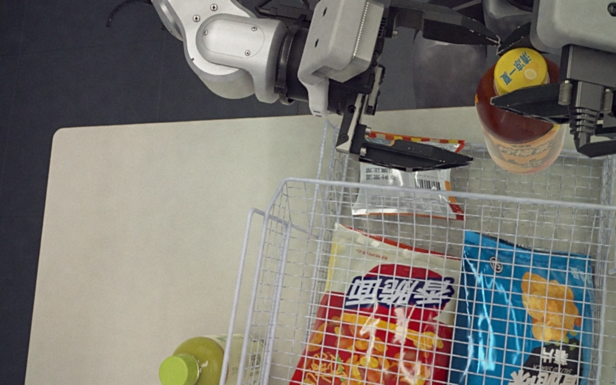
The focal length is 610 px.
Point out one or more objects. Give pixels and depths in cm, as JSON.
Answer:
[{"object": "white wire basket", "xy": [271, 337], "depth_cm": 50.9}]

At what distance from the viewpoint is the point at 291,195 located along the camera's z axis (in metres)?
0.701

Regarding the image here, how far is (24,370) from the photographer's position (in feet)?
5.395

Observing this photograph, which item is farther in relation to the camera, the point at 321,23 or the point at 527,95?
the point at 321,23

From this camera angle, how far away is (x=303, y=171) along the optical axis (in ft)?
2.303

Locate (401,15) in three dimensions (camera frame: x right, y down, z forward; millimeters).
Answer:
(65, -123, 425)

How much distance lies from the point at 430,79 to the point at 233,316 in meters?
0.471

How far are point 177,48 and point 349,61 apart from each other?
4.735 ft

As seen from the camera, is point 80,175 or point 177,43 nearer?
point 80,175

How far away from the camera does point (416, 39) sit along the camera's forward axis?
790 millimetres

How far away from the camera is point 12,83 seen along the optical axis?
184.9 cm

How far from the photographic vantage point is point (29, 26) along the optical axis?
1871mm

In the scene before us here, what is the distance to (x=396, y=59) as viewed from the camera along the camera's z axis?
1.494 m

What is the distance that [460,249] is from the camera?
0.626m

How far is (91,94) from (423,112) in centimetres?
132.5

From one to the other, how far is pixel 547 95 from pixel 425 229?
340 millimetres

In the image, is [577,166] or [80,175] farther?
[80,175]

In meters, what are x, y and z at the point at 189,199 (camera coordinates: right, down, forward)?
(-0.143, 0.008, 0.740)
